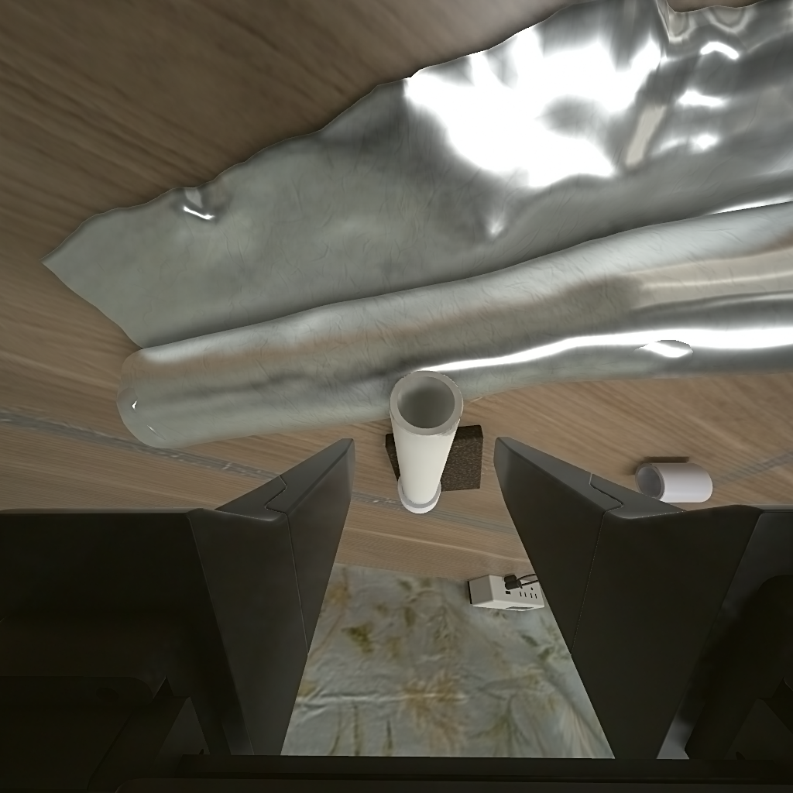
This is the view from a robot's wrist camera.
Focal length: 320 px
How far am I from the short white hollow cylinder at pixel [688, 480], measured at the fingertips?
=> 287mm
How far must the end effector move forward until its tips are level with pixel [434, 448]?
=> 10mm
Does pixel [253, 249] lie on the left-hand or right-hand side of the gripper?
=> Left
Compute the lateral displacement of pixel [434, 448] from the center of the fingertips.
=> Right by 4mm
how far forward along the tool axis is pixel [240, 168] relative to the finger tips
=> 36mm
If I want the fingers aimed exactly at pixel [240, 168], how do I shift them without going forward?
=> Left by 66mm, up by 94mm
Suppose you drive the end effector forward by 30mm. Would you still come up short of pixel [253, 249]? Answer yes or no.
=> Yes
